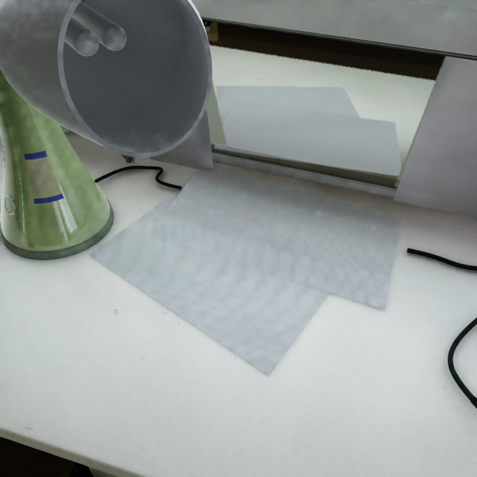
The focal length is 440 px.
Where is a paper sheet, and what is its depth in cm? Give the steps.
Pixel: (272, 230)
Endpoints: (176, 196), (393, 263)
Size in pixels = sqrt((393 - 176)^2 + (263 - 196)^2) = 227 px
True size ≈ 29.4 cm
Distance = focal length * true size / size in pixels = 440 * 29.4 / 227 = 57.0 cm
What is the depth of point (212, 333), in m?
0.455
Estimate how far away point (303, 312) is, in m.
0.479
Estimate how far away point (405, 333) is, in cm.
46.8
